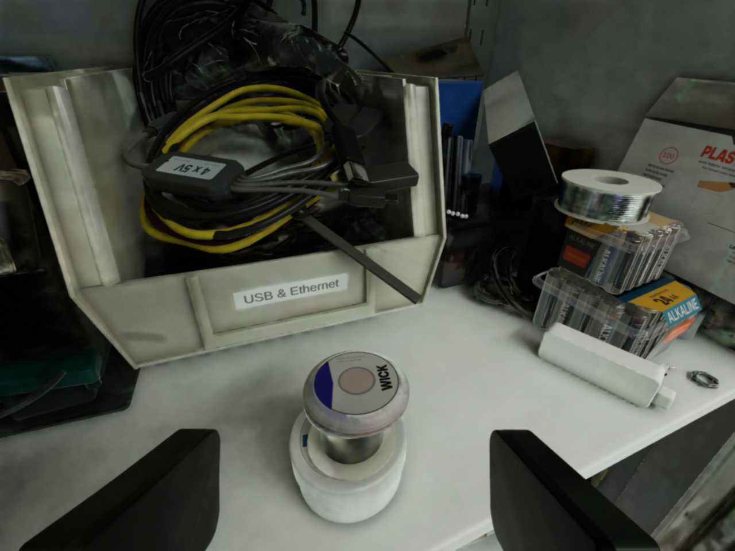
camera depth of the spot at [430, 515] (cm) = 18
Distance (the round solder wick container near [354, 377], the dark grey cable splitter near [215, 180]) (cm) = 13
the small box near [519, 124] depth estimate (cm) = 30
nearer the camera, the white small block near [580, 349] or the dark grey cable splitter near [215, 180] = dark grey cable splitter
